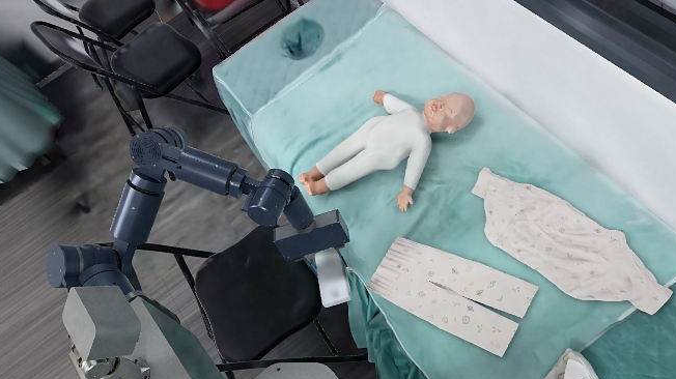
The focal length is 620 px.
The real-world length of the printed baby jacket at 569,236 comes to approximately 48 cm.
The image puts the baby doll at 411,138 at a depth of 165 cm.
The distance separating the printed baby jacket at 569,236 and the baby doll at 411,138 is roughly 49 cm.
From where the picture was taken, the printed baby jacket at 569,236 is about 147 cm away.
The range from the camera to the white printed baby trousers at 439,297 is 148 cm.
